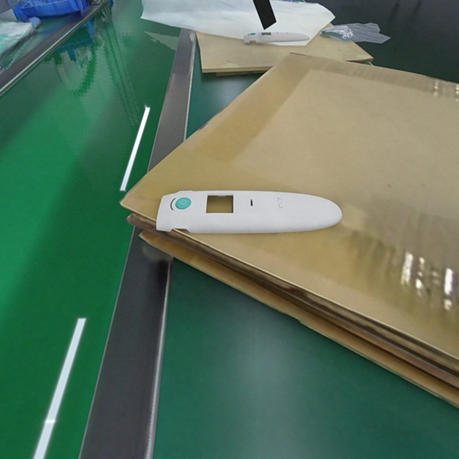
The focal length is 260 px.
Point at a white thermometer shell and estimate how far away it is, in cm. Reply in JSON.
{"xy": [289, 207], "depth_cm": 18.7}
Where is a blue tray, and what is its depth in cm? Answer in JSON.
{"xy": [62, 13], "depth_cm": 72.5}
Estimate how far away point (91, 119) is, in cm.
40.2
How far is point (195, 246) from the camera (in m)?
0.194
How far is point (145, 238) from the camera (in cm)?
23.8
